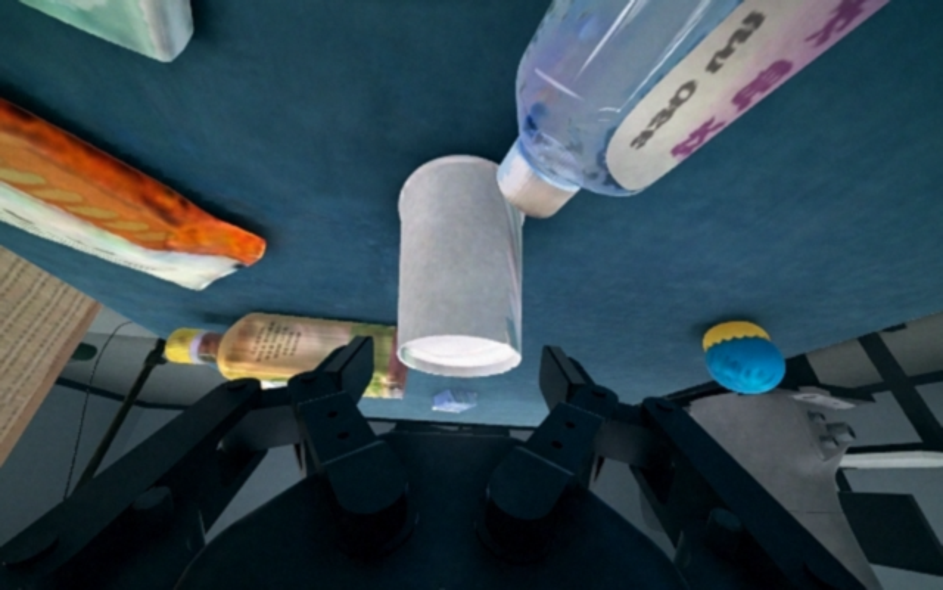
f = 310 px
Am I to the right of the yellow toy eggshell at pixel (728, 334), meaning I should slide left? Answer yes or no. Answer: No
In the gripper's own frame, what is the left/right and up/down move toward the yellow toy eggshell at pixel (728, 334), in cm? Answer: Right by 22.5 centimeters, down by 3.1 centimeters
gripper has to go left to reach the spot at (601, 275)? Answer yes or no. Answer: No
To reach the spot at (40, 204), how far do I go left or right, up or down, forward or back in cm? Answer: Left by 18.6 centimeters, up by 7.1 centimeters, forward by 0.8 centimeters
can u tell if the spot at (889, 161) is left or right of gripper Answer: Right
